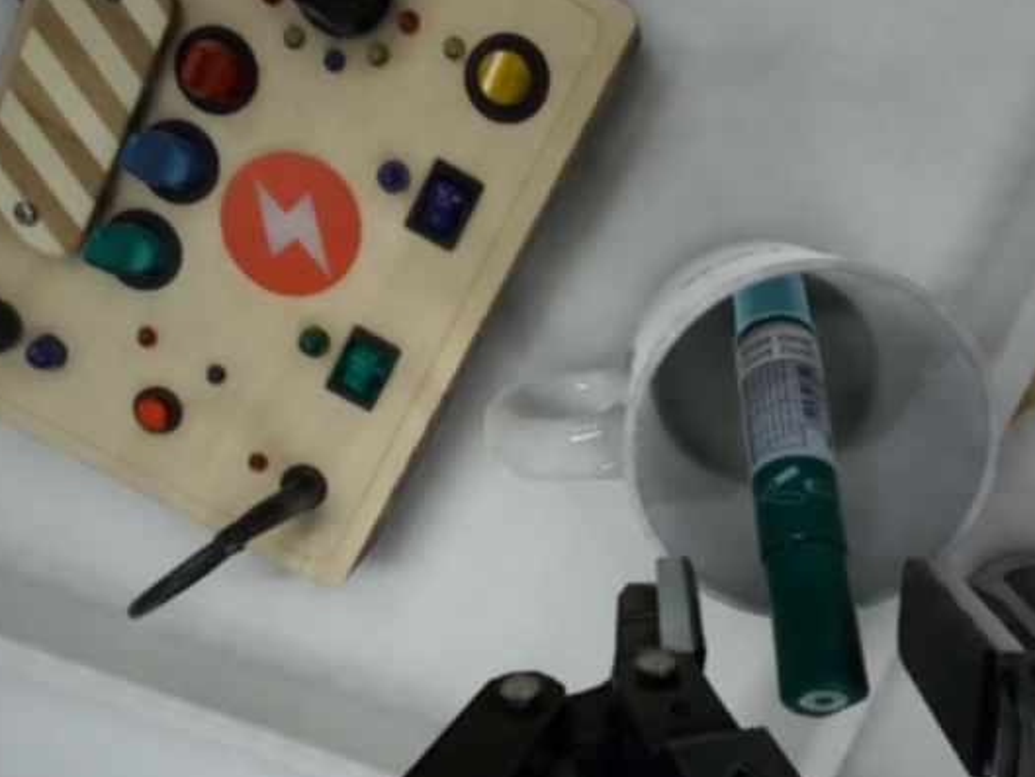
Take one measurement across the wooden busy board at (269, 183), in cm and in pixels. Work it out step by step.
True size ≈ 14.9 cm
Endpoints: (6, 47), (504, 305)
Apparent size = √((504 − 6)² + (305 − 47)²) = 561 px
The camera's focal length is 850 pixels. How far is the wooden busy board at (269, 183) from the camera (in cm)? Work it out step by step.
Depth = focal length × true size / apparent size = 850 × 14.9 / 561 = 22.6 cm
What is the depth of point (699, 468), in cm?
26.5
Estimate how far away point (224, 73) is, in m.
0.224
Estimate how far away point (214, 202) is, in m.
0.239
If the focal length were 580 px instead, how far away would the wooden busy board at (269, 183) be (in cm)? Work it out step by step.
Depth = focal length × true size / apparent size = 580 × 14.9 / 561 = 15.4 cm
